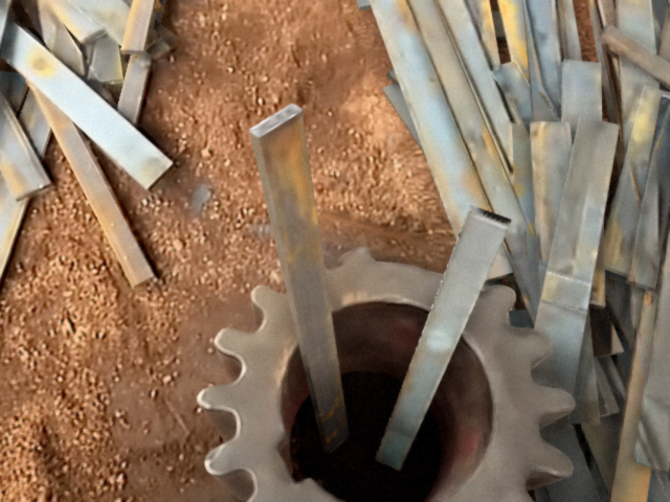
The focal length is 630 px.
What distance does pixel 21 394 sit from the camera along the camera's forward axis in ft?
1.55

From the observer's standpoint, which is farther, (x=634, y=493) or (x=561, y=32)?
(x=561, y=32)

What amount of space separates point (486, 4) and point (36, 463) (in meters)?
0.55

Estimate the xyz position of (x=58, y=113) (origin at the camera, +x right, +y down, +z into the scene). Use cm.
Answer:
(-24.9, -12.4, 57.0)

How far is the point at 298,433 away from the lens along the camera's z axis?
465 mm

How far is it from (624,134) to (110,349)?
1.469 feet

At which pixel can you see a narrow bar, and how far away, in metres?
[139,21], 0.569 metres

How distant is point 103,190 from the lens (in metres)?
0.54

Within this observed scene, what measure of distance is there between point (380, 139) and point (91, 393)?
0.32m

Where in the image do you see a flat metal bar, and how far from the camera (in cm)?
(305, 253), 28.7 cm

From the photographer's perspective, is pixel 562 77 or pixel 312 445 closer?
pixel 312 445

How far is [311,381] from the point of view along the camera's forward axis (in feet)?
1.21

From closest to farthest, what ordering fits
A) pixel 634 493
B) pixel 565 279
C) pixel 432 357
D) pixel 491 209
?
pixel 432 357
pixel 634 493
pixel 565 279
pixel 491 209

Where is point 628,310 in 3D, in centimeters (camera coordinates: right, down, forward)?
(21.8, 4.4, 47.1)

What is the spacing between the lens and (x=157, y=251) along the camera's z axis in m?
0.53

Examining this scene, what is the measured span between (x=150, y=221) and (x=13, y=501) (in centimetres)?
23.2

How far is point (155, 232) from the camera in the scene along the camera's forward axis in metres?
0.53

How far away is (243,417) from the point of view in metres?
0.32

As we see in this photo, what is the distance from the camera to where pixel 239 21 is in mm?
628
